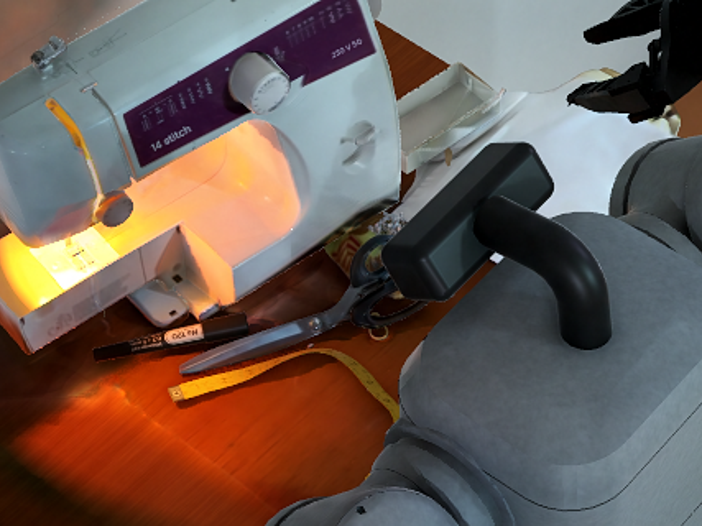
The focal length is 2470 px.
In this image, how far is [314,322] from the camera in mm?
2212

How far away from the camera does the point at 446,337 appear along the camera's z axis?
1.582m

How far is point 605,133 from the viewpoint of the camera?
90.25 inches

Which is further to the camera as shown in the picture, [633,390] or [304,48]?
[304,48]

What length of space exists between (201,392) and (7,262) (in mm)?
205

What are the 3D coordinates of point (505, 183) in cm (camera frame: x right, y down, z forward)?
(9.9, -5.1, 157.9)

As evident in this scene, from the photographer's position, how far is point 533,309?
1586 mm

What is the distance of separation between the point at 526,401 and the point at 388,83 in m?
0.673

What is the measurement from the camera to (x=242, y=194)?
221.0 centimetres

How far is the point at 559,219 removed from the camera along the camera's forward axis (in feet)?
5.395

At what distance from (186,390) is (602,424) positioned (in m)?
0.719

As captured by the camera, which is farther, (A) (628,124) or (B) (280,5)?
(A) (628,124)

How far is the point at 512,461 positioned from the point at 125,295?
0.743 meters

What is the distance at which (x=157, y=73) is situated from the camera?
6.640 ft

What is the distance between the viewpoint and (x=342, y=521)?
1.500 meters

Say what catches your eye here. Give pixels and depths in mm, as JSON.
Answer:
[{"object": "black handled scissors", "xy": [374, 280], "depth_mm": 2221}, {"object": "white tray", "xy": [461, 110], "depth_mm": 2323}, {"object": "black marker", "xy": [188, 337], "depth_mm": 2209}, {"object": "yellow tape measure", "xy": [369, 383], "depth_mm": 2183}, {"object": "black cylinder", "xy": [119, 350], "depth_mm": 2206}]

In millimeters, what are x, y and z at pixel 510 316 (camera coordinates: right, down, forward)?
(102, 34, 1583)

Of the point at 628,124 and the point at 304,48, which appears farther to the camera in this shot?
the point at 628,124
